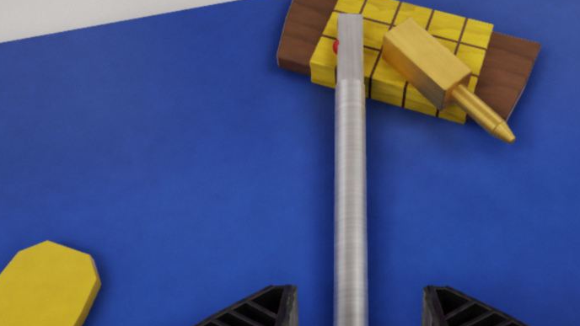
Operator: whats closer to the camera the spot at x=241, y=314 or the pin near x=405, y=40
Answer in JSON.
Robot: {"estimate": "spot at x=241, y=314"}
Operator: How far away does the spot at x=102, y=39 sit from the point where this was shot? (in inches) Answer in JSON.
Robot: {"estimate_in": 8.0}
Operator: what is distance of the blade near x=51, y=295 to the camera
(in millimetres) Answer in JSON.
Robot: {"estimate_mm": 159}
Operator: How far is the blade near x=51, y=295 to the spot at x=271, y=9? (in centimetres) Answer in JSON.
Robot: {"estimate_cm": 10.5}
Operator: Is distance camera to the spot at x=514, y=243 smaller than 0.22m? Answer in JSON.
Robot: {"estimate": true}
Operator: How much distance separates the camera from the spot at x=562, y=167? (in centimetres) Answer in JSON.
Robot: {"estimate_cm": 16.9}
